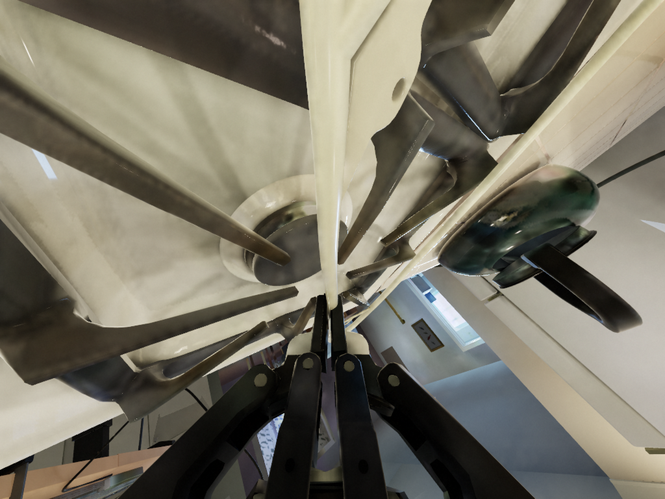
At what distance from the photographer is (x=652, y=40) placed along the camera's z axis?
15.5 centimetres

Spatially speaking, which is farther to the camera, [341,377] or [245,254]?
[245,254]

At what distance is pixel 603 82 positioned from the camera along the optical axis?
0.166 metres

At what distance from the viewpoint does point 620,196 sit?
1.836ft

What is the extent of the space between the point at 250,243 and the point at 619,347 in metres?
1.112

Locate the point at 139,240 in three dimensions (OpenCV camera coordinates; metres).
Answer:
(-0.099, -0.004, 0.098)

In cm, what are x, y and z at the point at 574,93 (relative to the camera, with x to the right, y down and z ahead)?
(11.2, -7.2, 8.9)

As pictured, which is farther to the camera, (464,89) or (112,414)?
(112,414)

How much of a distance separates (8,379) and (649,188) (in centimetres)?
112.5

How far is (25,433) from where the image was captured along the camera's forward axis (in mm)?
121

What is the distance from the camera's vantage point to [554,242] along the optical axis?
0.852 ft

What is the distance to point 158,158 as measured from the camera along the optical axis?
0.259 feet

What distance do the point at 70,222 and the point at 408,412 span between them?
0.476ft

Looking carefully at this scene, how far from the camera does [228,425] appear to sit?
0.220 feet

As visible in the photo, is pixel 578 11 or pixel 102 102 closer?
pixel 102 102

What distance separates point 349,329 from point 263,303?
0.147m

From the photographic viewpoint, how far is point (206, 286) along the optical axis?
14.8 centimetres

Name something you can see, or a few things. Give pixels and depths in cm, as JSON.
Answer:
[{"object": "white hanger", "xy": [377, 59], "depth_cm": 2.9}, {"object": "stove grate", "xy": [75, 355], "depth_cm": 6.5}, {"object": "kettle", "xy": [508, 240], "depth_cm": 25.9}]
